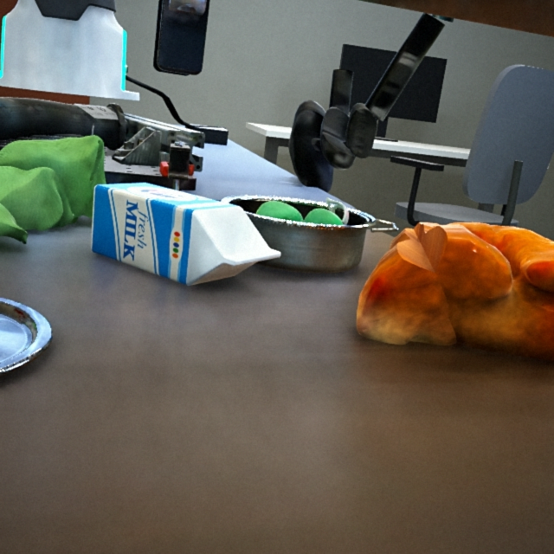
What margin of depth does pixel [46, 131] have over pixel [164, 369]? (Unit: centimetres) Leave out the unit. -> 45.1
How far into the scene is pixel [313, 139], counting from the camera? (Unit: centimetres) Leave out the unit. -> 77.2
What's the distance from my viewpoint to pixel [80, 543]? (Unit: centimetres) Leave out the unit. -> 13.9
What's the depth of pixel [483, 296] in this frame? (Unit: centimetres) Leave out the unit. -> 27.7
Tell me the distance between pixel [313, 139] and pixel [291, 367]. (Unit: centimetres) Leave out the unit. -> 56.1
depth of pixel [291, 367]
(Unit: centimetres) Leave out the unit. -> 24.7
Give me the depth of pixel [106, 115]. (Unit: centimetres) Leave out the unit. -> 72.7
